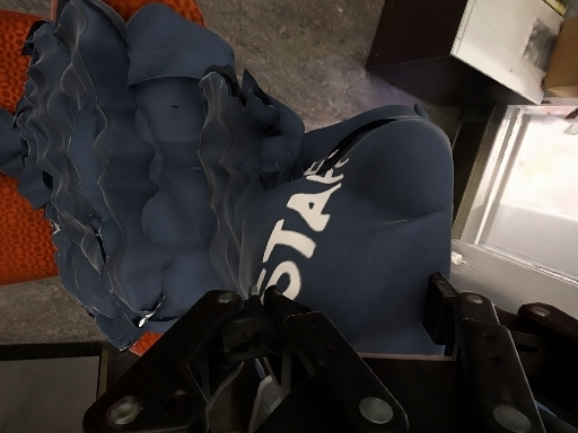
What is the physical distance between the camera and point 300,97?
1.398 meters

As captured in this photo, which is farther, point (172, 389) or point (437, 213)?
point (437, 213)

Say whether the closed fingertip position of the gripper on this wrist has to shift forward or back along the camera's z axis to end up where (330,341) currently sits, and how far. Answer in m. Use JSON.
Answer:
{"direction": "back", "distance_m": 0.083}

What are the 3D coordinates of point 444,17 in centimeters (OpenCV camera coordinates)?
(50.5, -64.8, 114.9)

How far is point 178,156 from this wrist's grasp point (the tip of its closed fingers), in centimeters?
19.4

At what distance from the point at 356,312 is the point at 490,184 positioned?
1.884 meters

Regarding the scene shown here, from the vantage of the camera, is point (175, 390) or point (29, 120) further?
point (29, 120)

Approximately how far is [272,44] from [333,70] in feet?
0.904

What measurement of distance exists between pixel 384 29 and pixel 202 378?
5.222 ft

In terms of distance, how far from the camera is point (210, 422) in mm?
1624

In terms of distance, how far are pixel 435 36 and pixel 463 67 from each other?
0.138 metres

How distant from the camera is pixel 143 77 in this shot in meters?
0.287

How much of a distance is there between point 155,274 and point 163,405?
0.865 feet

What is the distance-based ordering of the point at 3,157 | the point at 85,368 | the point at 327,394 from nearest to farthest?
the point at 327,394
the point at 3,157
the point at 85,368

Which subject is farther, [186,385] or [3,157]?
[3,157]

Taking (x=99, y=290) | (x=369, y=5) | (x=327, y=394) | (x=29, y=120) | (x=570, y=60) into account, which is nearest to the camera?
(x=327, y=394)

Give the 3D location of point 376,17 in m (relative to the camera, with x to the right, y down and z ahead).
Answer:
(0.358, -0.815, 1.444)

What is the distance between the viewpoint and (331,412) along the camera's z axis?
0.071m

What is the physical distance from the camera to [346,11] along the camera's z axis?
4.539 ft

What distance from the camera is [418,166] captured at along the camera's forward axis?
145 millimetres

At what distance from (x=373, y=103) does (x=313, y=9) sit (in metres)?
0.451

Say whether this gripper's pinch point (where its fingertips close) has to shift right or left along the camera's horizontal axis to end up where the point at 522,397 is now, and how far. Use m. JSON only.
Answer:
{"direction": "right", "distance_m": 0.017}

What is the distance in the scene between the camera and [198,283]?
31.8 centimetres

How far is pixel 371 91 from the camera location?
1.527m

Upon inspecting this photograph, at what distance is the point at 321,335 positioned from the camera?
0.288ft

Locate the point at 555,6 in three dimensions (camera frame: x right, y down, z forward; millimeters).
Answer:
(1005, -793, 1329)

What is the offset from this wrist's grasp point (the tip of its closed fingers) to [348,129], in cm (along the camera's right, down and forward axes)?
(0.8, -8.2, 6.0)
